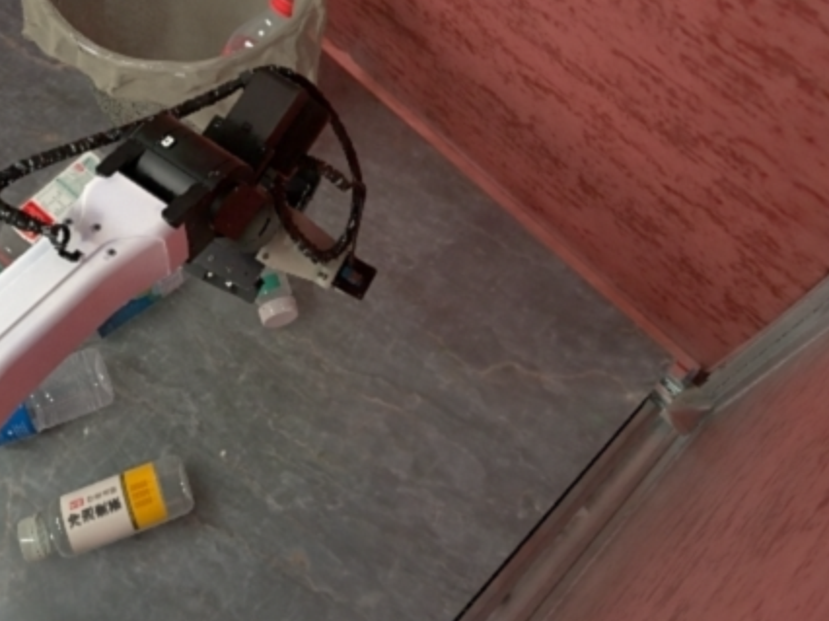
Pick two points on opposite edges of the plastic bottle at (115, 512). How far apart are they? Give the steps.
True size ≈ 5.3 cm
Edge pixels: (103, 481), (124, 536)
Apparent size = sqrt((124 - 103)^2 + (536 - 481)^2) = 59 px
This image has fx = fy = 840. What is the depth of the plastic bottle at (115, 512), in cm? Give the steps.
Distance = focal length * true size / apparent size = 840 * 5.3 / 59 = 75.5 cm
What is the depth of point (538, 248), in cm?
102.1
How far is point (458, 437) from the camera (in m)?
0.89
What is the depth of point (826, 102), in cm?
65.7
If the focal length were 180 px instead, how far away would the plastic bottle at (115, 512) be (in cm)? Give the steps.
Distance = focal length * true size / apparent size = 180 * 5.3 / 59 = 16.2 cm
